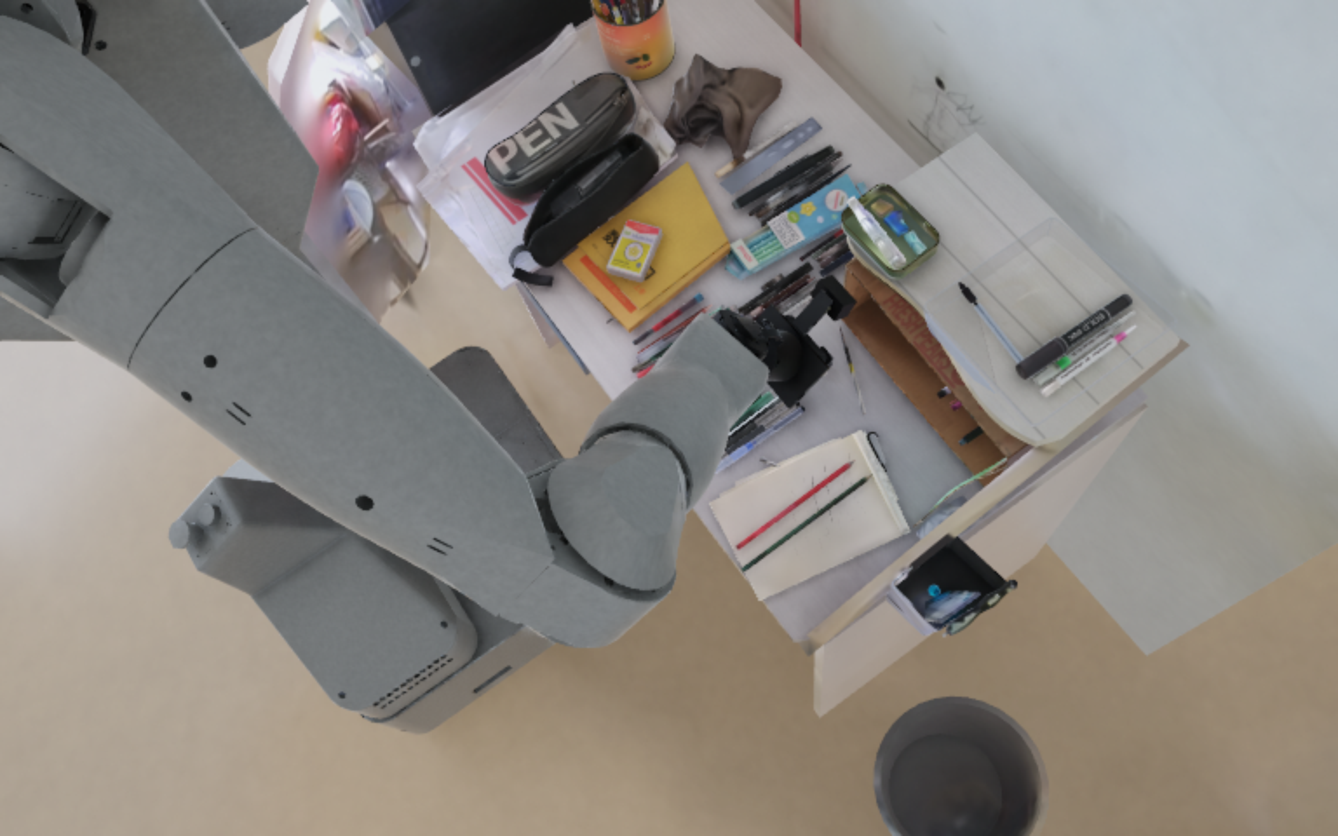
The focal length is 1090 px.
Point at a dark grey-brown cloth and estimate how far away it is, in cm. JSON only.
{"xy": [718, 100], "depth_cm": 143.4}
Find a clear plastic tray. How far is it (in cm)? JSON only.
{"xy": [948, 305], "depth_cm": 115.9}
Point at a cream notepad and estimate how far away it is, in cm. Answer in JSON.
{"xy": [774, 486], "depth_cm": 127.8}
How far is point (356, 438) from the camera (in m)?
0.615
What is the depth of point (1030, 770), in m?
1.577
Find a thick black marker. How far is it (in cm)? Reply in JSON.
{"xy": [1028, 371], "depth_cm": 109.9}
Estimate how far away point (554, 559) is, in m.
0.663
